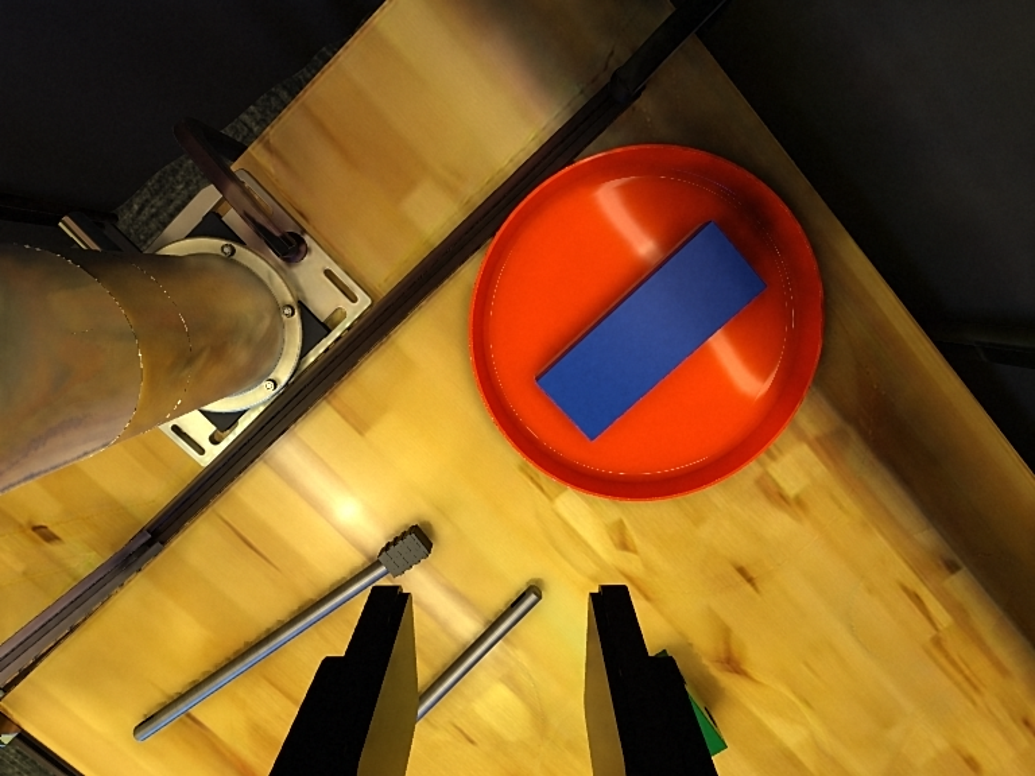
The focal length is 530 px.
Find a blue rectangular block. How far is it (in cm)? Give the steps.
Position in the image: (616, 342)
Endpoints: (560, 408), (738, 250)
Span in pixels = √((738 − 560)² + (408 − 250)²) = 238 px
Physical span ≈ 15.9 cm
Depth = focal length × physical span ÷ span in pixels = 530 × 15.9 ÷ 238 = 35.4 cm
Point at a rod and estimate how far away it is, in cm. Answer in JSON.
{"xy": [489, 640], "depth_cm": 42.7}
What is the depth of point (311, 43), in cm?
101.1
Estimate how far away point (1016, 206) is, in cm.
43.1
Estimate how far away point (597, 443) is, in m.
0.410
